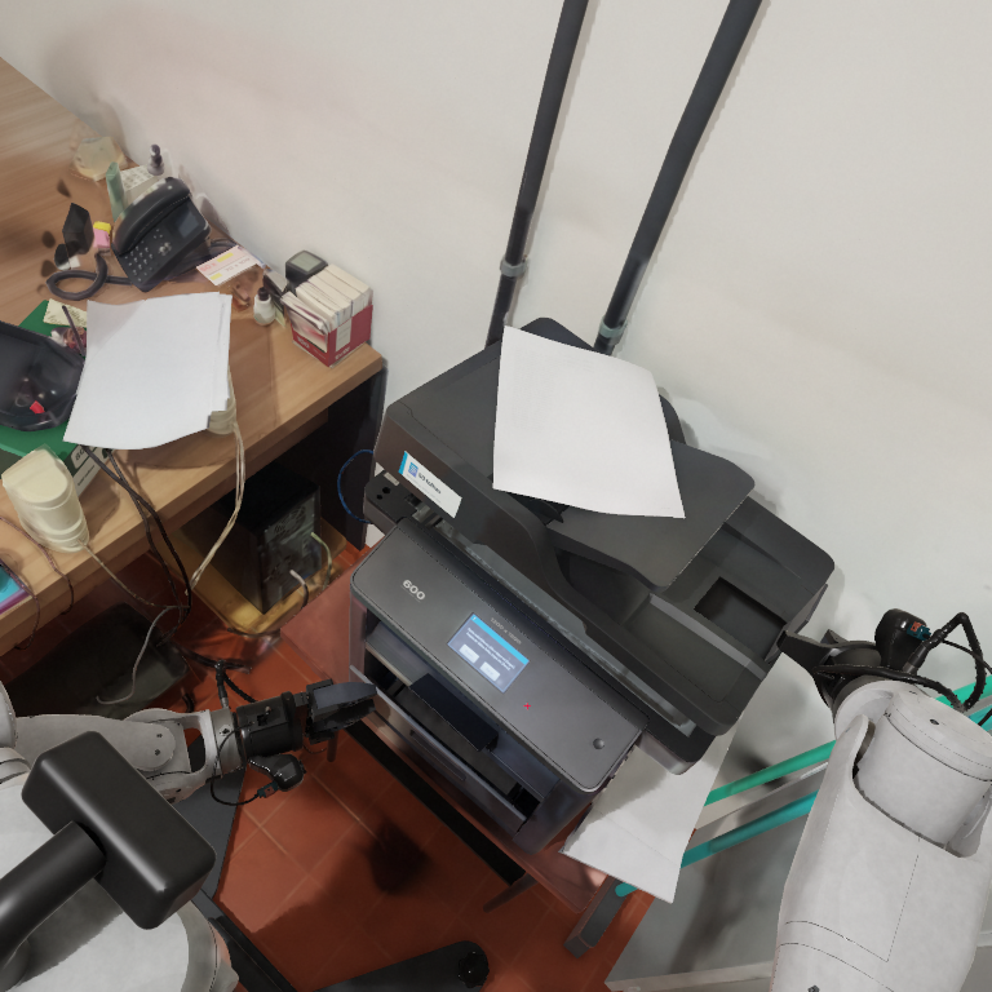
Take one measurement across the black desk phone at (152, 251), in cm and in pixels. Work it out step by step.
Actual size ≈ 18.9 cm
Opposite edges: (123, 269), (206, 219)
Size in the image = √((206 - 123)² + (269 - 219)²) = 97 px
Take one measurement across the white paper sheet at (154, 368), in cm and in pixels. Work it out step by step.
Actual size ≈ 19.7 cm
Opposite edges: (90, 363), (213, 374)
Size in the image = √((213 - 90)² + (374 - 363)²) = 123 px
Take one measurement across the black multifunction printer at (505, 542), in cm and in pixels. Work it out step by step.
Actual size ≈ 47.4 cm
Opposite edges: (381, 428), (716, 736)
Size in the image = √((716 - 381)² + (736 - 428)²) = 455 px
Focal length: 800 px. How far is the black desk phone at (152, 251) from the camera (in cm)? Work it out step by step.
Depth = focal length × actual size / size in the image = 800 × 18.9 / 97 = 155.9 cm
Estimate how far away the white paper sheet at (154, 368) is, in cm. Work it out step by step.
Depth = focal length × actual size / size in the image = 800 × 19.7 / 123 = 128.1 cm
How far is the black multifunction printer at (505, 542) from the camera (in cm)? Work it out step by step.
Depth = focal length × actual size / size in the image = 800 × 47.4 / 455 = 83.3 cm
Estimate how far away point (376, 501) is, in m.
0.959
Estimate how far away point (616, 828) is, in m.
1.155
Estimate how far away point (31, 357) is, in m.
1.292
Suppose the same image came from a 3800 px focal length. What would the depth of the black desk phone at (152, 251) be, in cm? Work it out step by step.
Depth = focal length × actual size / size in the image = 3800 × 18.9 / 97 = 740.4 cm
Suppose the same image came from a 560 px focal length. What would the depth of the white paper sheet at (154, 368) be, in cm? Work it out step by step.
Depth = focal length × actual size / size in the image = 560 × 19.7 / 123 = 89.7 cm
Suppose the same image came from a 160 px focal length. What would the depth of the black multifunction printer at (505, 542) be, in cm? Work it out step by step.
Depth = focal length × actual size / size in the image = 160 × 47.4 / 455 = 16.7 cm
